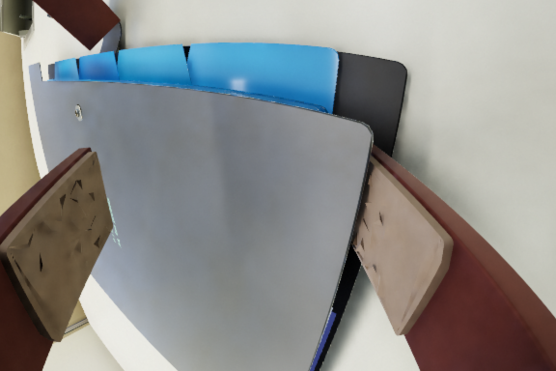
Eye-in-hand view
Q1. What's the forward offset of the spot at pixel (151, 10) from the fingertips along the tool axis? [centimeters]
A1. 9.3 cm

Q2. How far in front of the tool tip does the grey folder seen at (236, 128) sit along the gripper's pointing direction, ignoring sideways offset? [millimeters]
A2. 12 mm

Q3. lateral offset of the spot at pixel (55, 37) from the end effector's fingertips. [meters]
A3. 0.187 m left

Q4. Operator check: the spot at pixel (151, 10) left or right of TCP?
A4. left

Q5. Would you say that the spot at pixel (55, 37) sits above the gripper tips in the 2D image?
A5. yes

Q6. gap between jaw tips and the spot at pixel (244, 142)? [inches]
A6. 0.5 in

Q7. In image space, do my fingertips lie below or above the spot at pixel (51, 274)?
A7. above

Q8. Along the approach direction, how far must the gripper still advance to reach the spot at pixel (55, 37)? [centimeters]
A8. 24.8 cm

